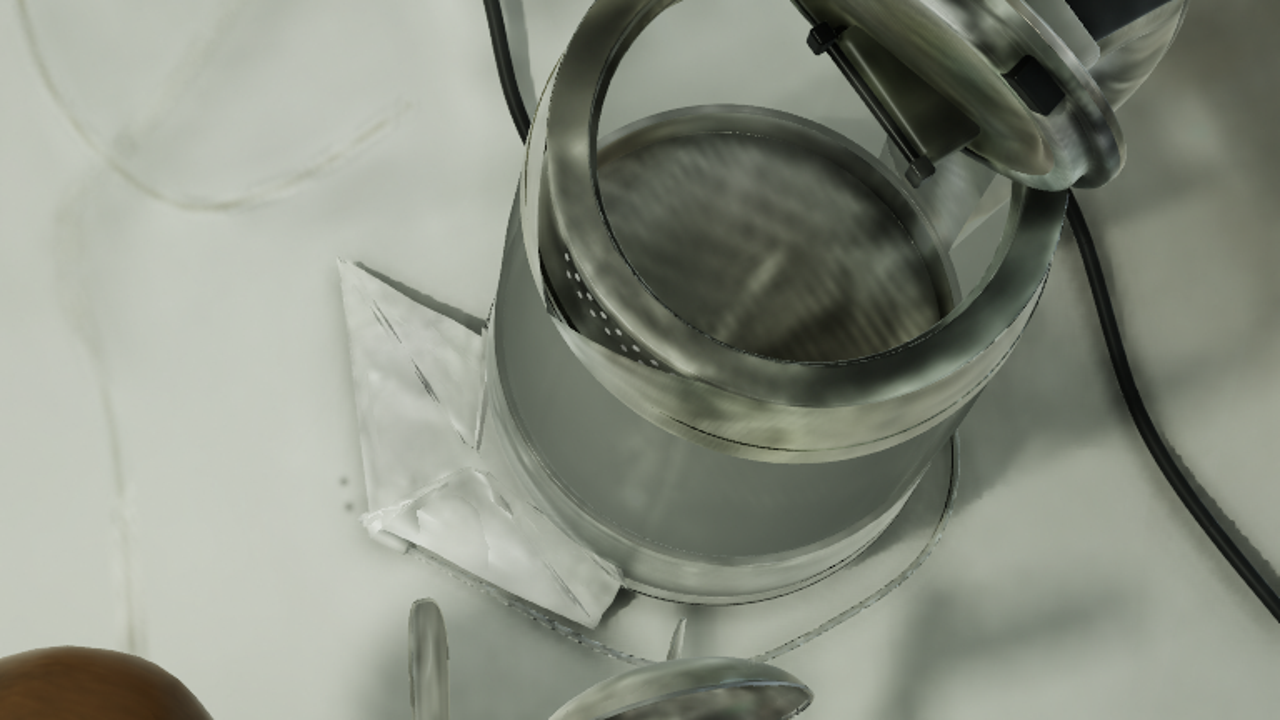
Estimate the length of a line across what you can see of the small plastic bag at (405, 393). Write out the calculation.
Actual size ~ 12.4 cm
Opposite edges: (340, 277), (518, 596)
Size in the image = sqrt((518 - 340)**2 + (596 - 277)**2) = 365 px
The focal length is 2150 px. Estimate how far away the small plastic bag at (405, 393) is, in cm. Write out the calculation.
Distance from the camera = focal length * actual size / size in the image = 2150 * 12.4 / 365 = 73.0 cm
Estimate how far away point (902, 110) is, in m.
0.50
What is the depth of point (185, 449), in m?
0.72
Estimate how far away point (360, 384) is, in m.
0.72
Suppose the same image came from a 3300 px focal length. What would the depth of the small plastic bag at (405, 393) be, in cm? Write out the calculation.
Distance from the camera = focal length * actual size / size in the image = 3300 * 12.4 / 365 = 112.1 cm
